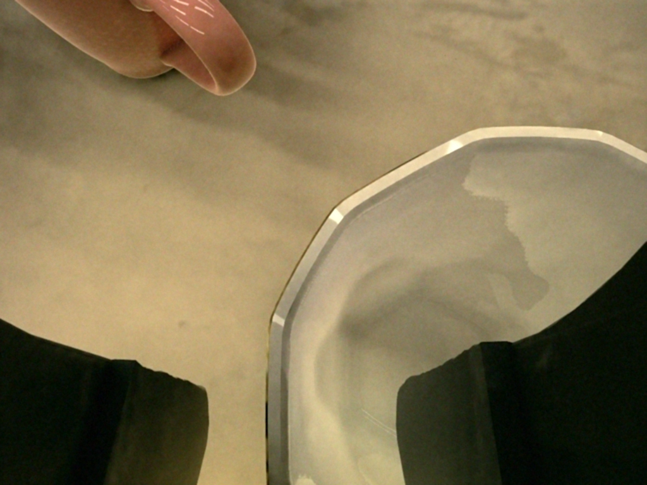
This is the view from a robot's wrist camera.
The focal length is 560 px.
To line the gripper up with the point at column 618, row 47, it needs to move one hundred sixteen millimetres to the right.
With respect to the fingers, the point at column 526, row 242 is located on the right.
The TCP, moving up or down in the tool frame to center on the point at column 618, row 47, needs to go forty-five millimetres up.
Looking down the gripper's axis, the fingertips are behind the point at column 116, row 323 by eighty millimetres.
